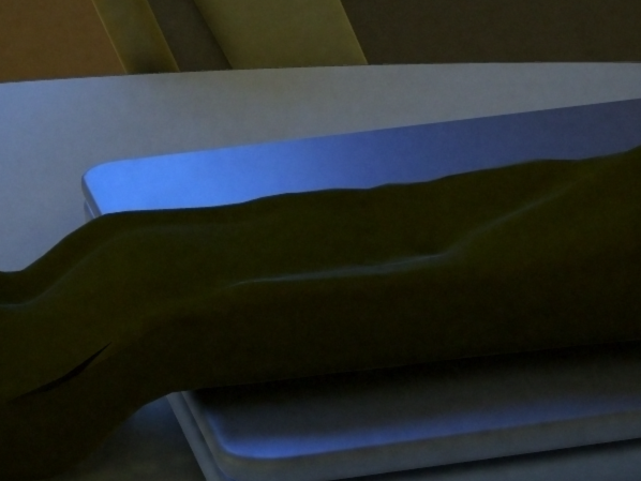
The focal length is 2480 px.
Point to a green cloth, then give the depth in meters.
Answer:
(251, 315), 0.470 meters

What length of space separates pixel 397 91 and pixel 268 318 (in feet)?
0.882

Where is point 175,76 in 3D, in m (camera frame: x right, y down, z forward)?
(-0.045, -0.051, 0.764)

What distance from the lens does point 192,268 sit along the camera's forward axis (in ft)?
1.603

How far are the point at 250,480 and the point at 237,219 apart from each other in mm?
83

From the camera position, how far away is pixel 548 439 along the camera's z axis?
1.496 feet

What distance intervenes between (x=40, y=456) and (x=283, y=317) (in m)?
0.054

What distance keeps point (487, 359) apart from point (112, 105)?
277 mm

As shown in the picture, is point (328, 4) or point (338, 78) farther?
point (328, 4)

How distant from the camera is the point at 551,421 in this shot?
457 mm

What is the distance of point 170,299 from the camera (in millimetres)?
478

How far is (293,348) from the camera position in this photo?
0.471m

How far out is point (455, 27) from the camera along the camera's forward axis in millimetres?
986

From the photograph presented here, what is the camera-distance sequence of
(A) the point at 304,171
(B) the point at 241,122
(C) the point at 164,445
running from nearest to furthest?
(C) the point at 164,445 < (A) the point at 304,171 < (B) the point at 241,122

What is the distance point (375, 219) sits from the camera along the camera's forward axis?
0.517 m

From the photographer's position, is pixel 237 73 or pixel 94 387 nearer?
pixel 94 387

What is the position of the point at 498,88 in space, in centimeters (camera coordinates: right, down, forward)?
(5.2, -4.5, 72.5)

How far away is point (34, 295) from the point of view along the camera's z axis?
1.705 ft
